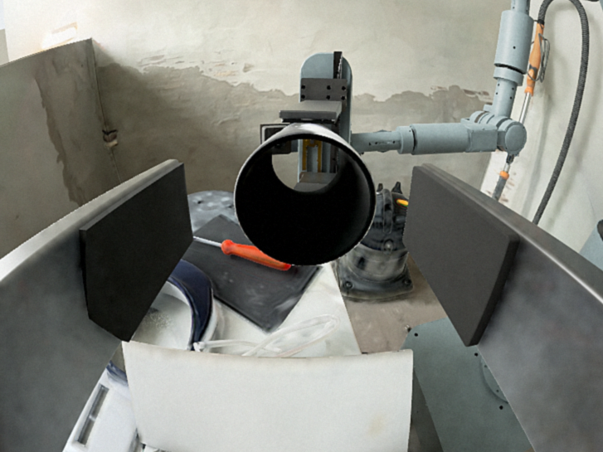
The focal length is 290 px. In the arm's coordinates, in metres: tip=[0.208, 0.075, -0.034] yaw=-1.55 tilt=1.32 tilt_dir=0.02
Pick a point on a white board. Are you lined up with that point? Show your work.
White board: pixel (210, 416)
Going straight down, the gripper lands at: (299, 259)
Gap right in the image ≈ -0.085 m
Gap up in the image ≈ -0.022 m
Image right, in the arm's axes = (cos(yaw), sin(yaw)) = (cos(-1.55), sin(-1.55)) = (0.021, -1.000)
Image up, in the arm's axes = (-sin(yaw), cos(yaw)) = (1.000, 0.021)
Move = gap right × image right + gap up × image up = -0.085 × (0.021, -1.000) + (-0.022) × (1.000, 0.021) = (-0.024, 0.085) m
Target = tip + move = (0.208, 0.075) + (-0.024, 0.085) = (0.184, 0.160) m
Distance to move = √((-0.024)² + 0.085²) = 0.088 m
Lined up (within 0.02 m)? 0.088 ≥ 0.02, so no
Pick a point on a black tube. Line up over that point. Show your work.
Black tube: pixel (333, 214)
Going straight down, the gripper lands at: (299, 259)
Gap right in the image ≈ 0.016 m
Gap up in the image ≈ 0.034 m
Image right, in the arm's axes = (cos(yaw), sin(yaw)) = (cos(-1.55), sin(-1.55)) = (0.021, -1.000)
Image up, in the arm's axes = (-sin(yaw), cos(yaw)) = (1.000, 0.021)
Move = gap right × image right + gap up × image up = 0.016 × (0.021, -1.000) + 0.034 × (1.000, 0.021) = (0.034, -0.015) m
Target = tip + move = (0.208, 0.075) + (0.034, -0.015) = (0.242, 0.060) m
Distance to move = √(0.034² + (-0.015)²) = 0.037 m
Lined up before the move (within 0.02 m)? 0.037 ≥ 0.02, so no
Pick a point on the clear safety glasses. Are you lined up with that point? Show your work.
Clear safety glasses: pixel (332, 319)
Going straight down, the gripper lands at: (299, 259)
Gap right in the image ≈ 0.033 m
Gap up in the image ≈ 0.107 m, after correcting for the viewing angle (in raw pixels, the point is below the landing spot)
Image right, in the arm's axes = (cos(yaw), sin(yaw)) = (cos(-1.55), sin(-1.55)) = (0.021, -1.000)
Image up, in the arm's axes = (-sin(yaw), cos(yaw)) = (1.000, 0.021)
Move = gap right × image right + gap up × image up = 0.033 × (0.021, -1.000) + 0.107 × (1.000, 0.021) = (0.108, -0.031) m
Target = tip + move = (0.208, 0.075) + (0.108, -0.031) = (0.316, 0.044) m
Distance to move = √(0.108² + (-0.031)²) = 0.112 m
Lined up (within 0.02 m)? 0.112 ≥ 0.02, so no
